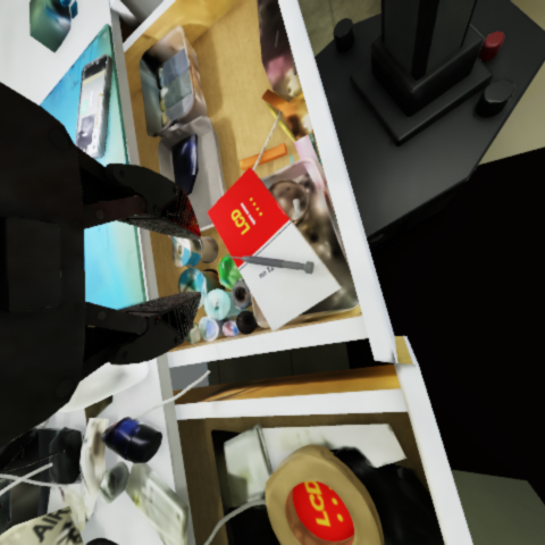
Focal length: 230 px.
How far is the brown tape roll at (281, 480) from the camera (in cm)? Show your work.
Real size ~ 12.0 cm
Opposite edges: (265, 494), (369, 494)
Size in pixels = 369 - 265 = 104 px
Distance from the camera = focal length * real size / size in pixels = 230 * 12.0 / 104 = 26.5 cm
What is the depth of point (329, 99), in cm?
68.0
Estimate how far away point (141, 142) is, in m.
0.454
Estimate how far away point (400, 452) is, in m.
0.229
